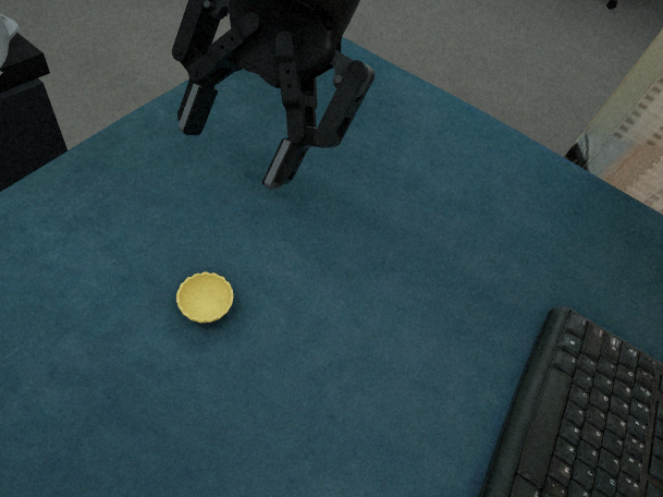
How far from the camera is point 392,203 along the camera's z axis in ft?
1.75

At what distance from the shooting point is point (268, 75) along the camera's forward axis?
307 mm

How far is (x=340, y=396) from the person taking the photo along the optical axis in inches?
15.59

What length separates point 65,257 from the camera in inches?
16.27

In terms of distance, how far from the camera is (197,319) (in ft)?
1.27

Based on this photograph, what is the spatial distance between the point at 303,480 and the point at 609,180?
0.62 metres

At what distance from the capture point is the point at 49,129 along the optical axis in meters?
0.57

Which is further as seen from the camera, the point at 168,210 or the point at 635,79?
the point at 635,79

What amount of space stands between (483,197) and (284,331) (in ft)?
1.02

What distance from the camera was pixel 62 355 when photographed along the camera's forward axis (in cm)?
36.8

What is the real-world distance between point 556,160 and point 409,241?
29.3 cm

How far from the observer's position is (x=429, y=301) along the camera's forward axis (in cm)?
46.9

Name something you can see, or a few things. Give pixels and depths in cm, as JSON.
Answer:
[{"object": "yellow small bowl", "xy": [197, 292], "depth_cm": 41.6}]

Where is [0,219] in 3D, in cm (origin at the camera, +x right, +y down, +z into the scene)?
(-30.3, -2.7, 42.0)

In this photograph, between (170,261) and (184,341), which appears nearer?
(184,341)

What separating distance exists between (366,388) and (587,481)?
0.20 meters

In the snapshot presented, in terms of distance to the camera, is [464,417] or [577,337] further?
[577,337]

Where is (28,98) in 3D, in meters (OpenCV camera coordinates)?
(-0.347, -0.172, 0.524)
